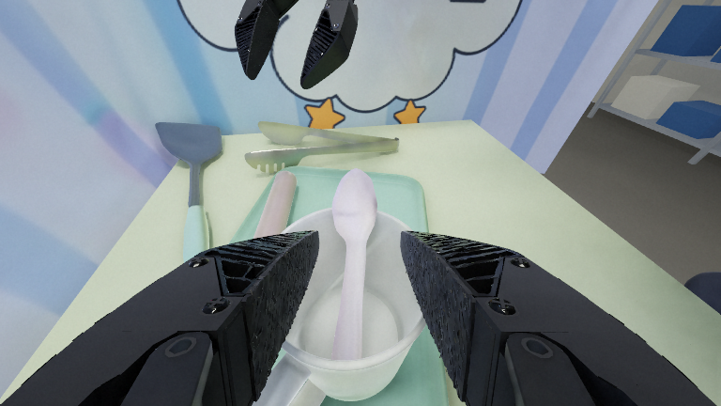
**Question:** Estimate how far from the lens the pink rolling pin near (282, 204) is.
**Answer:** 28.4 cm

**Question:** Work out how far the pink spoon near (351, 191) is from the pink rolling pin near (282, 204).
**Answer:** 15.0 cm

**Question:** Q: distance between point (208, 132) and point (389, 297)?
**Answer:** 43.2 cm

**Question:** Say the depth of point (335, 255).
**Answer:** 19.8 cm

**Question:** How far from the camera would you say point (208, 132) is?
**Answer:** 43.5 cm

